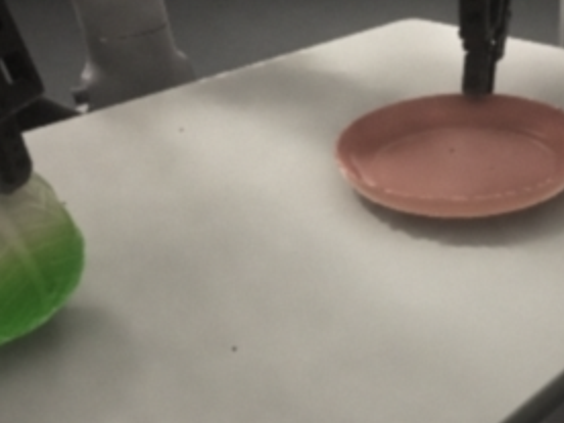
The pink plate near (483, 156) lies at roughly 53.7 centimeters from the camera.
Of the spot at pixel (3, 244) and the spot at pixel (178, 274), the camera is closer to the spot at pixel (3, 244).
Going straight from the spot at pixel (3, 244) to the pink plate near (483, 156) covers 35.5 centimeters.
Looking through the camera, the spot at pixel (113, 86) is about 92.8 centimeters away.
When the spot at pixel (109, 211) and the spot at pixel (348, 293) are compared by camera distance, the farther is the spot at pixel (109, 211).
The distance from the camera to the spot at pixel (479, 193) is 48.6 centimeters.
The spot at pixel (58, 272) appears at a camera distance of 39.8 centimeters.
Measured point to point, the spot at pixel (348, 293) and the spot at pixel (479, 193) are 14.4 centimeters apart.
